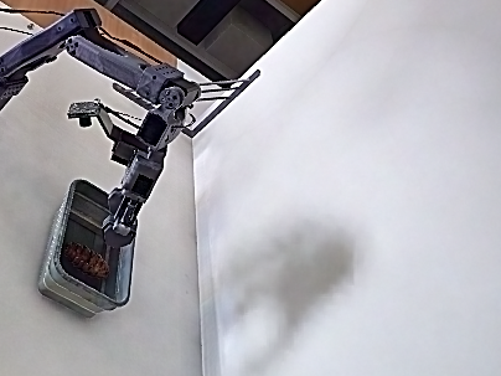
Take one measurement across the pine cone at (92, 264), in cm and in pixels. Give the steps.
Physical span ≈ 6.5 cm
Opposite edges: (65, 248), (108, 274)
Span in pixels = √((108 - 65)² + (274 - 248)²) = 50 px
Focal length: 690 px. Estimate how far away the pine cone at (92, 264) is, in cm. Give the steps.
Depth = focal length · physical span / span in pixels = 690 · 6.5 / 50 = 89.7 cm
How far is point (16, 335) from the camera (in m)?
0.779
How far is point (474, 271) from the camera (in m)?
0.672
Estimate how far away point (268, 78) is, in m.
1.199
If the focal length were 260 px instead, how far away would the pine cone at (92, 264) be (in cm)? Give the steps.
Depth = focal length · physical span / span in pixels = 260 · 6.5 / 50 = 33.8 cm
